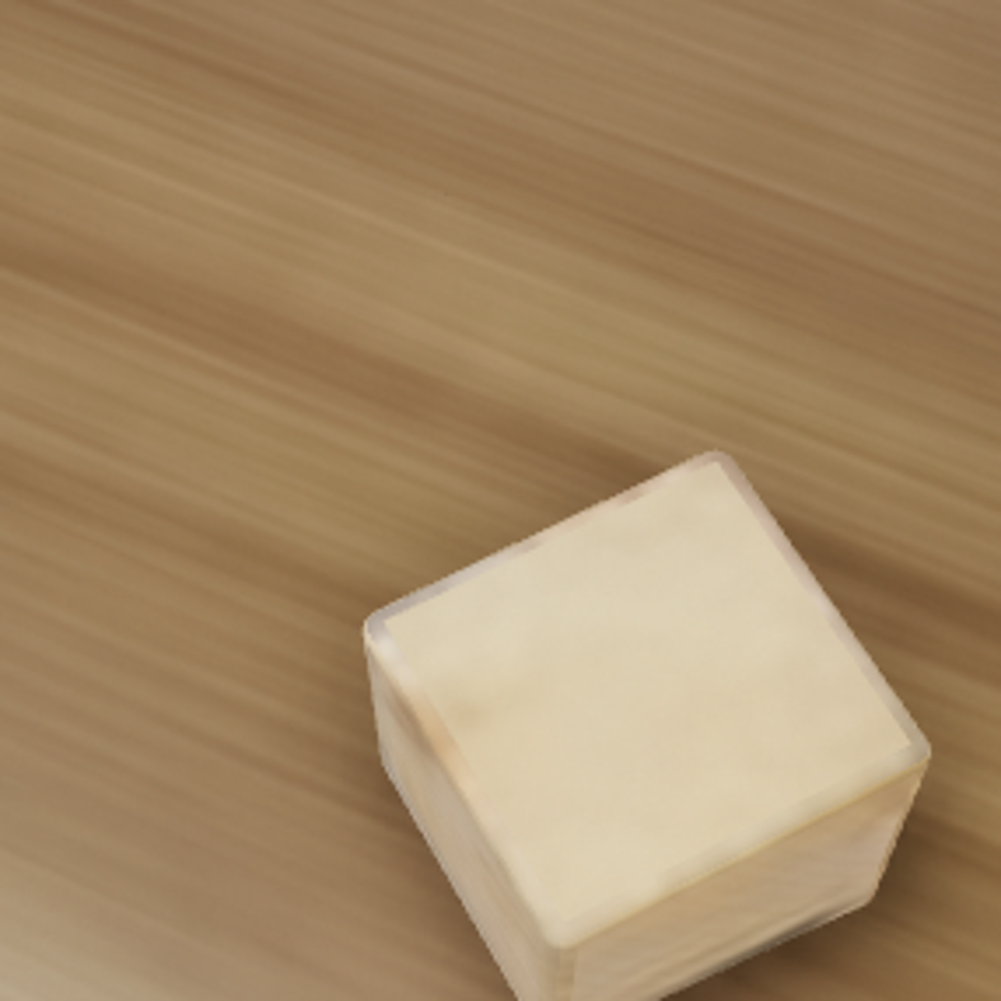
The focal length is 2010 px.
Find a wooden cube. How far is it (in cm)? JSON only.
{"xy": [642, 736], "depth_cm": 14.1}
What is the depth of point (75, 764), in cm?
17.3
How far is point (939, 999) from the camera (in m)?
0.163
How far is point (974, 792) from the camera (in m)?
0.170
